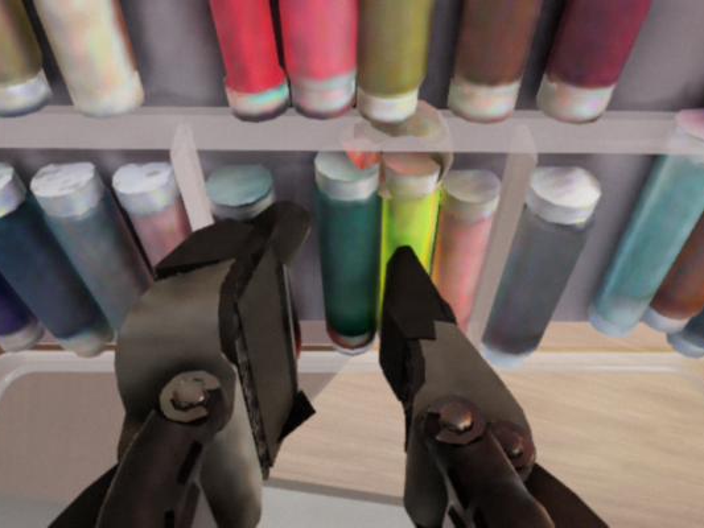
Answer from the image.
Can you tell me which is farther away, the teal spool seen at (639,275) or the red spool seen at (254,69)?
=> the teal spool
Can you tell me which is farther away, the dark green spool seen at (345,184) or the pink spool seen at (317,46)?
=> the dark green spool
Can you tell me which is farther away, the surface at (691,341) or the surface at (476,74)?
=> the surface at (691,341)
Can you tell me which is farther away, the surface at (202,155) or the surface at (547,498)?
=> the surface at (202,155)
